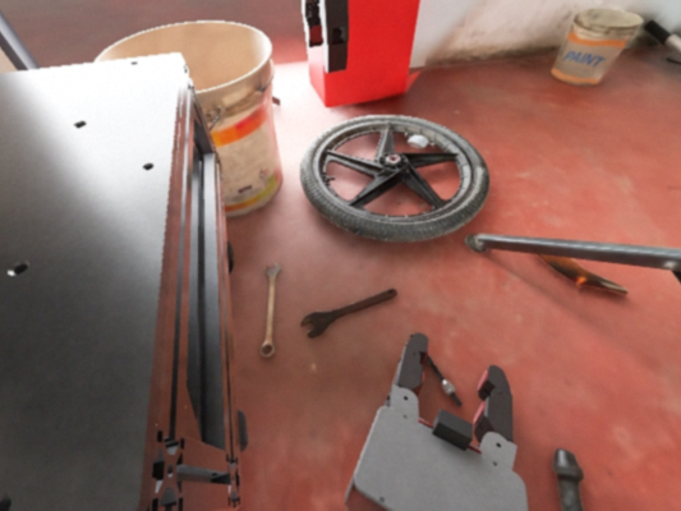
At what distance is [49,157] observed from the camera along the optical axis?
11.35 inches

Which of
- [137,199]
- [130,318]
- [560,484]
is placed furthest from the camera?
[560,484]

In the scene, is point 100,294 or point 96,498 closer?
point 96,498

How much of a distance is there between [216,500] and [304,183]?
673 millimetres

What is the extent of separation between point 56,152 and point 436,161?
0.795m

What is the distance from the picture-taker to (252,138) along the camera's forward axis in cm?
66.0

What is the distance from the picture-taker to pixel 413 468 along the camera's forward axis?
34.6 centimetres

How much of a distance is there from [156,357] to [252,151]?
0.582 meters

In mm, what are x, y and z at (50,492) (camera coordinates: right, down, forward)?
(-131, 106, 139)

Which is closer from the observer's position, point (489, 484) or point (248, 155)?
point (489, 484)

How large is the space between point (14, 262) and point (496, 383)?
1.905 feet

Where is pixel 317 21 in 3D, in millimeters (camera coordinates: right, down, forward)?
(-47, -477, 642)

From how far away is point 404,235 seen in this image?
0.699 metres

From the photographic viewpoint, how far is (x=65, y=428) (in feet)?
0.507

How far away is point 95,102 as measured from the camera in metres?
0.349

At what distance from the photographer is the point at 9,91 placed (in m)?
0.367

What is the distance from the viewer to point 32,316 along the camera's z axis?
191 mm

